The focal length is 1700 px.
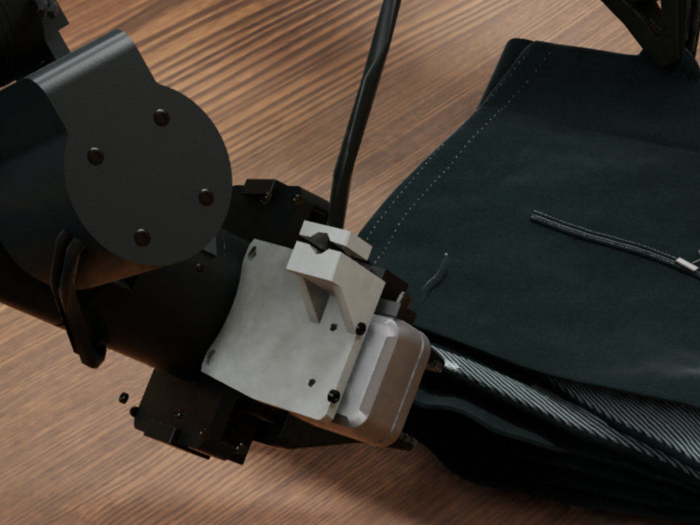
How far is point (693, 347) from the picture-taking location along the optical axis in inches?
27.63

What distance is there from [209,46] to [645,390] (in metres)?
0.389

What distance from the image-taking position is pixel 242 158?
0.881 metres

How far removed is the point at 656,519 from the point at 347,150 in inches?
9.66

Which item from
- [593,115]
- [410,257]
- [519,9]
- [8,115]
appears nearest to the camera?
[8,115]

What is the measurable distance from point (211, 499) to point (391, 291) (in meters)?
0.176

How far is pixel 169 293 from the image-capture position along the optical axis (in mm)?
593

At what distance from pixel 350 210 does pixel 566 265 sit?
0.458ft

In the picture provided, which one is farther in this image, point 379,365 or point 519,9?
point 519,9

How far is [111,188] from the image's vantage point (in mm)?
506

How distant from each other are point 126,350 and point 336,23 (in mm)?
409

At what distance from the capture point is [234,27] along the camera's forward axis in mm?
970

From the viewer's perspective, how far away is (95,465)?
724mm

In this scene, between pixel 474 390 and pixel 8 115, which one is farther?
pixel 474 390

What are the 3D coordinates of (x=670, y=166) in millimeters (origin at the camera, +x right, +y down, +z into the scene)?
(151, -45, 796)

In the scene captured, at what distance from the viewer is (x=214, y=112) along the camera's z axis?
2.984 ft

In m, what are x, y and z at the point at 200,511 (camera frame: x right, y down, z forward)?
(-0.062, 0.104, 0.705)

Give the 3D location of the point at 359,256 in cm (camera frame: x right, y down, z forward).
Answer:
(0.3, -0.2, 55.2)

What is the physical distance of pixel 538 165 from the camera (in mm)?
801

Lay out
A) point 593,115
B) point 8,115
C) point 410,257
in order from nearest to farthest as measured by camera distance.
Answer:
1. point 8,115
2. point 410,257
3. point 593,115

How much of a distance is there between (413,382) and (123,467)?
0.198 m

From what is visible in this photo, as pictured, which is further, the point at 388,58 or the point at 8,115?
the point at 388,58

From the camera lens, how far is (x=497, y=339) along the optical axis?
71.1cm
